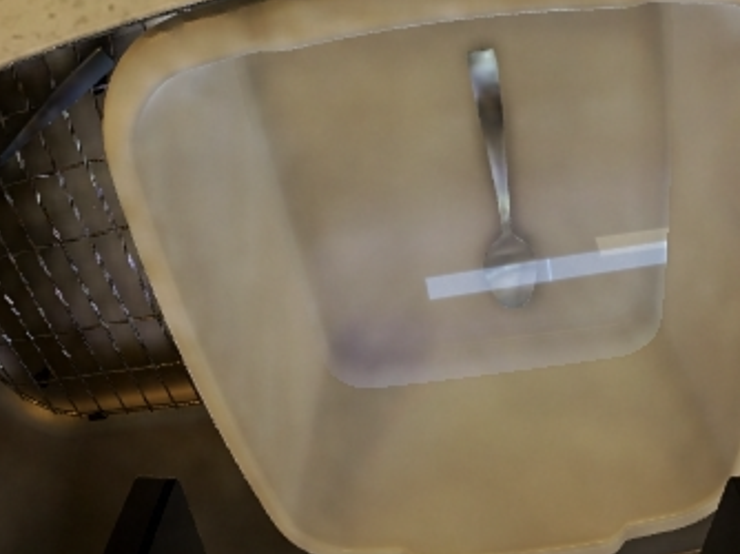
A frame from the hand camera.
the depth at the fork?
A. 67.7 cm
B. 42.8 cm
C. 17.0 cm
D. 27.0 cm
B
Which direction, left or right, aligns the end effector with the fork?
A. left
B. right
A
Relative to the gripper, how far over to the left or right is the plastic dish tub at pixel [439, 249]?
left: 0.4 cm
Robot, how far forward along the gripper's axis is the plastic dish tub from your fingertips?
A. 34.2 cm
B. 132.3 cm
C. 260.2 cm
D. 67.2 cm
A
